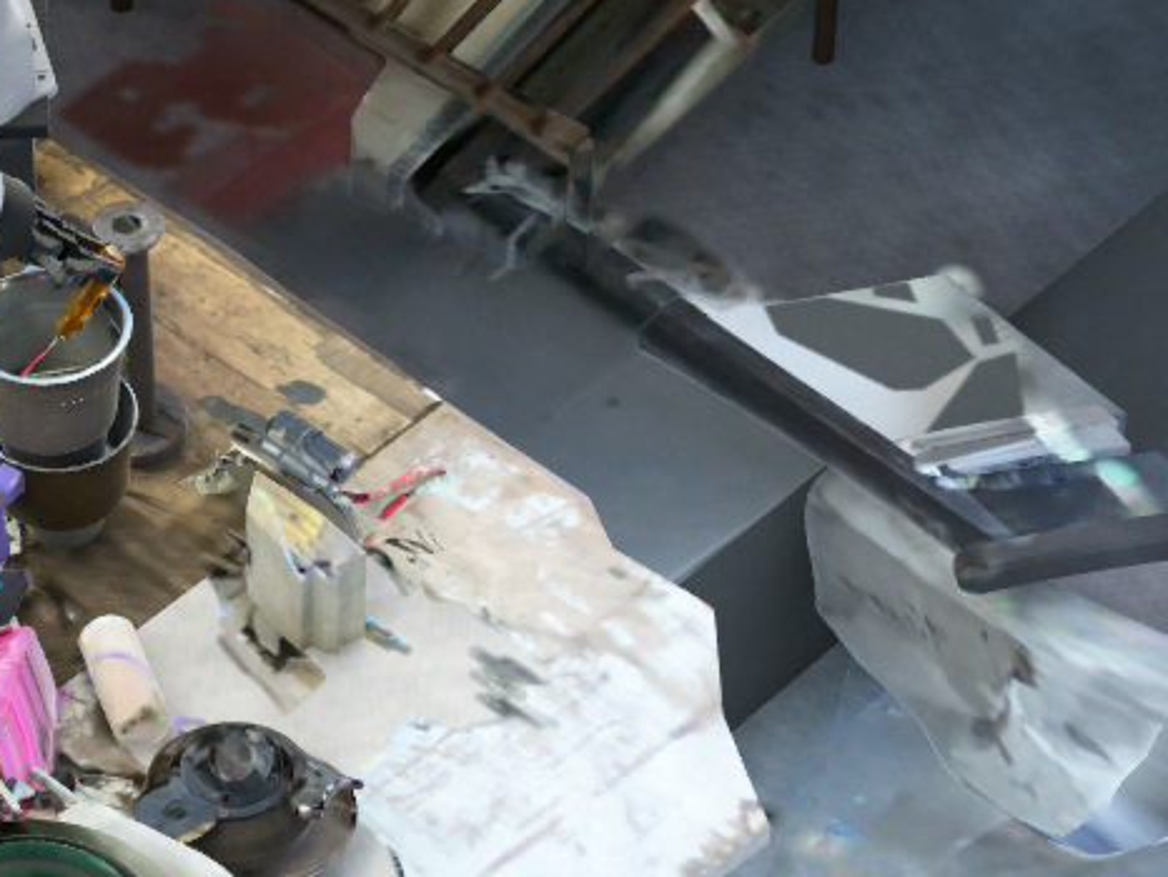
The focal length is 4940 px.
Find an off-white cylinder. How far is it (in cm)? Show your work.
Pixel: (134, 687)
Edges: (97, 619), (150, 744)
Apparent span = √((150 − 97)² + (744 − 619)²) = 136 px
Physical span ≈ 12.5 cm
Depth = focal length × physical span ÷ apparent span = 4940 × 12.5 ÷ 136 = 454.0 cm
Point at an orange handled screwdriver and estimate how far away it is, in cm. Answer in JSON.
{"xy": [91, 294], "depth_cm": 430.0}
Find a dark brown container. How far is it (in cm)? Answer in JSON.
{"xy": [71, 514], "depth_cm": 439.8}
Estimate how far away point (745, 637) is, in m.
5.731
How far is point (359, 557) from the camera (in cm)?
433.8
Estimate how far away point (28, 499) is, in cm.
438.5
